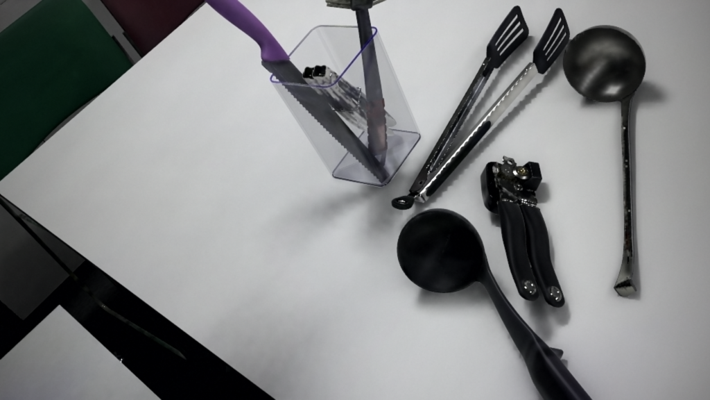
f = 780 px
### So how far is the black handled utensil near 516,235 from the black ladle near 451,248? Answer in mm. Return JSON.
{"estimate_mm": 78}

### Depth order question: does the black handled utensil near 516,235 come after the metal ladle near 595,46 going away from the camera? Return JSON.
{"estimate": false}

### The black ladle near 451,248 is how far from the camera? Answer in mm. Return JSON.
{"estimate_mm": 813}

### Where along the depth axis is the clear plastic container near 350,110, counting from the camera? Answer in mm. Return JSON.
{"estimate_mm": 876}

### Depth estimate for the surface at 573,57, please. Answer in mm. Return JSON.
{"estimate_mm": 908}

